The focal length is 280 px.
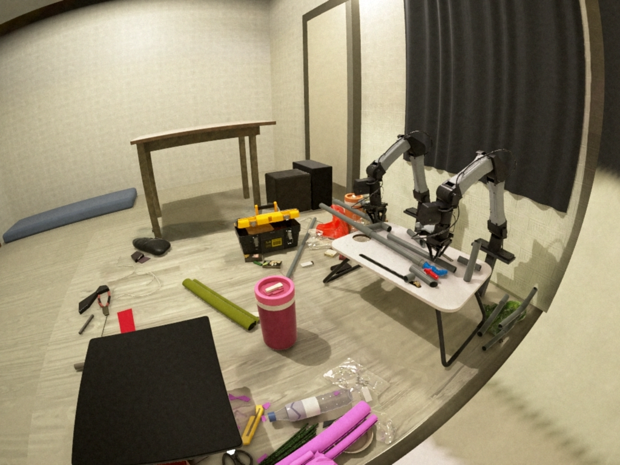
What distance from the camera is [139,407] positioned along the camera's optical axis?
449 mm

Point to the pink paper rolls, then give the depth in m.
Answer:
(350, 419), 0.618 m

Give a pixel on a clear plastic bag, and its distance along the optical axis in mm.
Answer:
[314, 239], 1697 mm

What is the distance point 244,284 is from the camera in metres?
1.314

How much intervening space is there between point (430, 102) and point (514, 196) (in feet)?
2.227

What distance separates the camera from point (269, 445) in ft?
1.982

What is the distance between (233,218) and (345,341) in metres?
1.421

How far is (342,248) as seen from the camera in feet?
3.662

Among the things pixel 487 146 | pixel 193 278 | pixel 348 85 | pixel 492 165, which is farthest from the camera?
pixel 348 85

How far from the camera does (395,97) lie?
156.2 centimetres

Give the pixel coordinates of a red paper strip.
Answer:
(127, 323)

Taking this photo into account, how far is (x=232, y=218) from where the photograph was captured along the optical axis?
2.089 m

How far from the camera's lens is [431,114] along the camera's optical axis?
134.2 centimetres

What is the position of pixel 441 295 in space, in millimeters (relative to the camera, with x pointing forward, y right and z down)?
(810, 423, 203)

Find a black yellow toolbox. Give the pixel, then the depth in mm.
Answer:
[273,241], 1568 mm

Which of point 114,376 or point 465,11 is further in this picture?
point 465,11

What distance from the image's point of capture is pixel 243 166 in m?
2.393

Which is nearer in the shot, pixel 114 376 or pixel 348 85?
pixel 114 376

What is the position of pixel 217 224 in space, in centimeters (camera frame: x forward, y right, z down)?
(200.1, -69.0, -6.1)

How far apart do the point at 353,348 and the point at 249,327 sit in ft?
1.343

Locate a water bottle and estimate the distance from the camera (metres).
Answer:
(306, 405), 0.678 metres

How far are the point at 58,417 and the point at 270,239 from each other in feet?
4.472

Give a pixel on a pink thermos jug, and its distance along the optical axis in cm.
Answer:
(282,332), 89.8 cm
